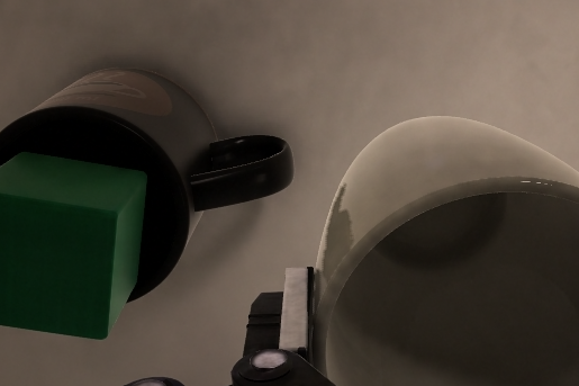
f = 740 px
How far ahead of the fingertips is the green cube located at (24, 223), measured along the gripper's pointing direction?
The green cube located at (24, 223): 7.7 centimeters.
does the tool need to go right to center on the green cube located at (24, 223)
No.
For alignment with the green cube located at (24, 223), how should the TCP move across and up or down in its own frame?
It's 13.3 centimeters left and 1.4 centimeters down in the gripper's frame.
